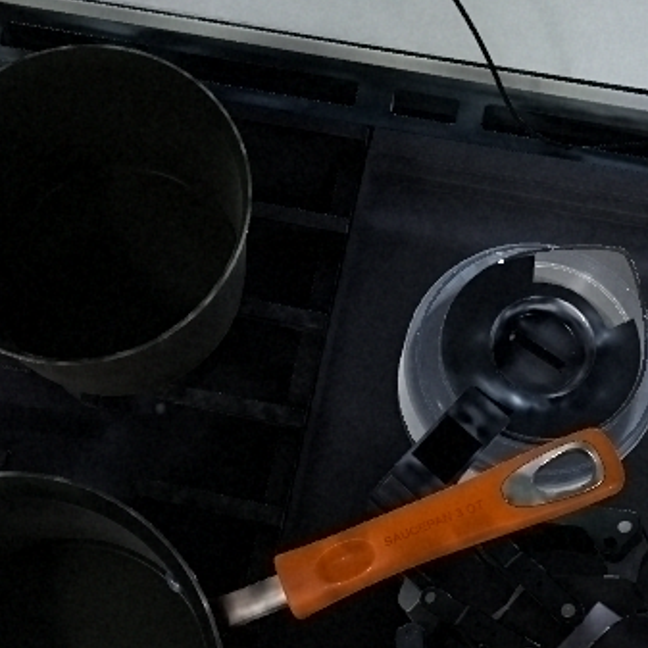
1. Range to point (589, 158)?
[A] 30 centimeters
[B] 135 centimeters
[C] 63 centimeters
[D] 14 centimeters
C
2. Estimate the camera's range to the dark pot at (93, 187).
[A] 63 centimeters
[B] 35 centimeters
A
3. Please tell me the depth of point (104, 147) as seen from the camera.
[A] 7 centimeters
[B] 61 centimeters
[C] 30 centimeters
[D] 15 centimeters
B
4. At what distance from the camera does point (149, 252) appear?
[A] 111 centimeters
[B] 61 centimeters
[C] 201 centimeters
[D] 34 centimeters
B
